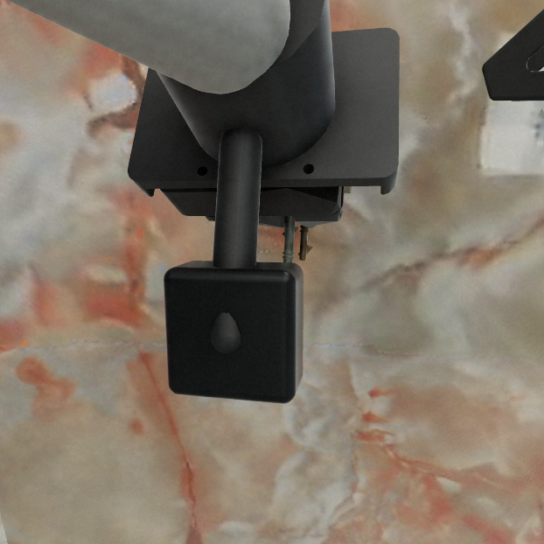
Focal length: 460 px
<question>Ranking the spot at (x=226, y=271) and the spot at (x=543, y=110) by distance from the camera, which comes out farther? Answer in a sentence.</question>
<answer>The spot at (x=543, y=110) is further.</answer>
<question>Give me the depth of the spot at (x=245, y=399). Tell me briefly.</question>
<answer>Looks like 5.6 inches.</answer>
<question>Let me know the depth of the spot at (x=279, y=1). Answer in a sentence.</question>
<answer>It's about 4.5 inches away.</answer>
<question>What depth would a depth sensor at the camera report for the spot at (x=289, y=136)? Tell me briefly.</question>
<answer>6.1 inches from the camera.</answer>
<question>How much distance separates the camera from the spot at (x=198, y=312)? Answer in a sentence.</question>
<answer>Its depth is about 5.5 inches.</answer>
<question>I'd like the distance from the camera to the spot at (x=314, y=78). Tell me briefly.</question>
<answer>About 5.5 inches.</answer>
